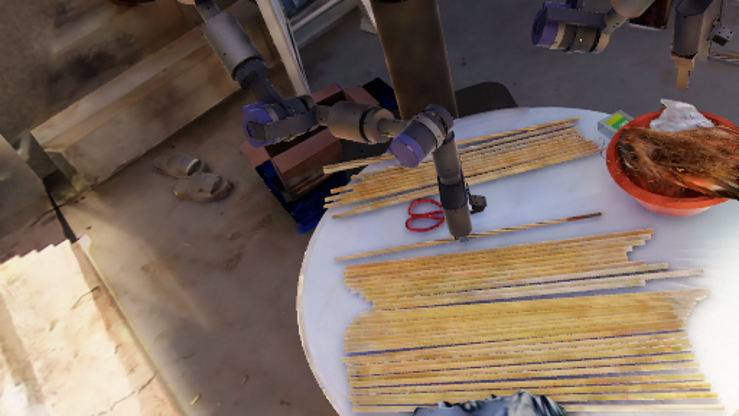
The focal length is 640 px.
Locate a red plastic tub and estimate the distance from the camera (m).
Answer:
[677, 208], 1.142 m

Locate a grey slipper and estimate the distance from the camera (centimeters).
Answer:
[212,184], 272.4 centimeters

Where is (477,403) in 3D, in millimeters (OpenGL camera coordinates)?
(176, -320, -1041)

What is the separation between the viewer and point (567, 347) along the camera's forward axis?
1.10 meters

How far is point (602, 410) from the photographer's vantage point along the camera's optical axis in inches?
39.82

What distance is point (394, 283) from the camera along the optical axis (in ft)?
4.18

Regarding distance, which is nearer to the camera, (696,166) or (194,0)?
(696,166)

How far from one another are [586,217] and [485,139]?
325 millimetres

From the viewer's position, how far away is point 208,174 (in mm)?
2720

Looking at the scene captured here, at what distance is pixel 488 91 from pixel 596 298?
42.56 inches

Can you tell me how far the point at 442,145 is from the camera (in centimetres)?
109.6

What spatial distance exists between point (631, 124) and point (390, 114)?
511 mm

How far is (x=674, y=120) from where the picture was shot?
1273mm

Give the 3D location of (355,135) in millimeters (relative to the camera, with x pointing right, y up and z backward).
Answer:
(-25, 133, -1161)

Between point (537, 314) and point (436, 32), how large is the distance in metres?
0.76

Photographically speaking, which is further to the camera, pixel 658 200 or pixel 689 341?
pixel 658 200

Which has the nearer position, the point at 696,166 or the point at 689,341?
the point at 689,341

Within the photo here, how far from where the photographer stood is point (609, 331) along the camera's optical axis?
3.594 feet

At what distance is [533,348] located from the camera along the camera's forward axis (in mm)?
1109
